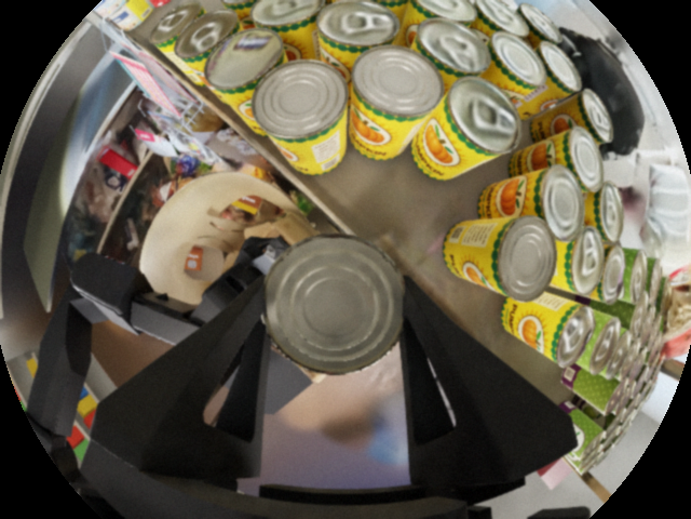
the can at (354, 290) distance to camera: 0.088m.
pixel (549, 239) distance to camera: 0.122m.
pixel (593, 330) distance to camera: 0.128m.
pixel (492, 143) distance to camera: 0.115m.
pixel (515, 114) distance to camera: 0.113m.
